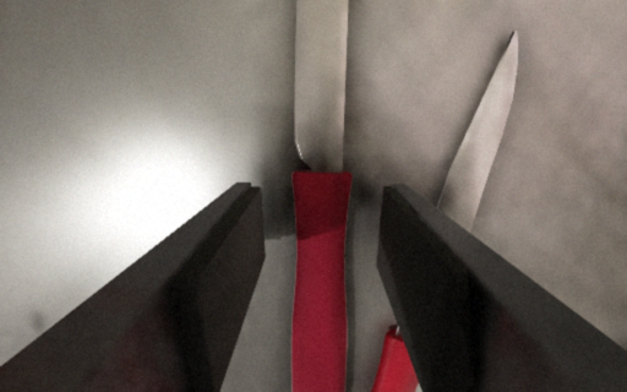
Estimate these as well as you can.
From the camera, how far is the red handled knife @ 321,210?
7.7 centimeters

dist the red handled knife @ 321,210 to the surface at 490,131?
5.3 centimeters

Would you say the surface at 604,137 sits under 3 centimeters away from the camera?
Nope

